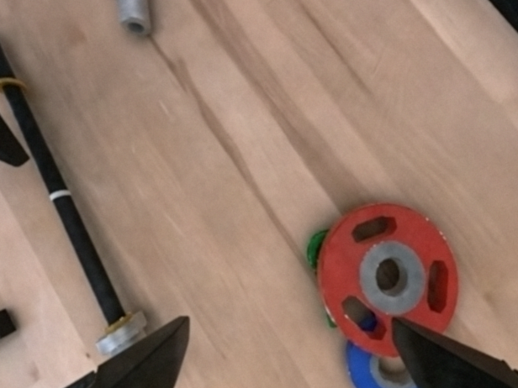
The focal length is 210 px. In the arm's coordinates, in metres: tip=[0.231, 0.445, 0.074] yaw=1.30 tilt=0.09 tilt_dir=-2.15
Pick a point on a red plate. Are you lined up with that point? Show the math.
Red plate: at (356, 271)
Going straight down, the gripper lands at: (287, 262)
Error right in the picture: about 0.045 m
Error up in the picture: about 0.003 m
Picture right, in the arm's axes = (cos(yaw), sin(yaw)) = (cos(1.30), sin(1.30)) = (0.267, 0.964)
Picture up, in the arm's axes = (-sin(yaw), cos(yaw)) = (-0.964, 0.267)
Move = error right * picture right + error up * picture up = 0.045 * (0.267, 0.964) + 0.003 * (-0.964, 0.267) = (0.009, 0.044) m
Target = tip + move = (0.231, 0.445) + (0.009, 0.044) = (0.240, 0.489) m
Length of the move = sqrt(0.009^2 + 0.044^2) = 0.045 m
Lined up (within 0.02 m)? 0.045 >= 0.02, so no
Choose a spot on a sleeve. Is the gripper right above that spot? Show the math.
Sleeve: at (136, 17)
Going straight down, the gripper lands at: (287, 262)
Error right in the picture: about -0.116 m
Error up in the picture: about 0.192 m
Picture right, in the arm's axes = (cos(yaw), sin(yaw)) = (cos(1.30), sin(1.30)) = (0.267, 0.964)
Picture up, in the arm's axes = (-sin(yaw), cos(yaw)) = (-0.964, 0.267)
Move = error right * picture right + error up * picture up = -0.116 * (0.267, 0.964) + 0.192 * (-0.964, 0.267) = (-0.216, -0.061) m
Target = tip + move = (0.231, 0.445) + (-0.216, -0.061) = (0.015, 0.384) m
Length of the move = sqrt((-0.216)^2 + (-0.061)^2) = 0.224 m
Lined up (within 0.02 m)? 0.224 >= 0.02, so no
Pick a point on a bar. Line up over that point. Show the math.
Bar: at (122, 337)
Going straight down, the gripper lands at: (287, 262)
Error right in the picture: about -0.114 m
Error up in the picture: about -0.044 m
Picture right, in the arm's axes = (cos(yaw), sin(yaw)) = (cos(1.30), sin(1.30)) = (0.267, 0.964)
Picture up, in the arm's axes = (-sin(yaw), cos(yaw)) = (-0.964, 0.267)
Move = error right * picture right + error up * picture up = -0.114 * (0.267, 0.964) + (-0.044) * (-0.964, 0.267) = (0.012, -0.122) m
Target = tip + move = (0.231, 0.445) + (0.012, -0.122) = (0.243, 0.323) m
Length of the move = sqrt(0.012^2 + (-0.122)^2) = 0.123 m
Lined up to begin with (within 0.02 m)? 0.123 >= 0.02, so no
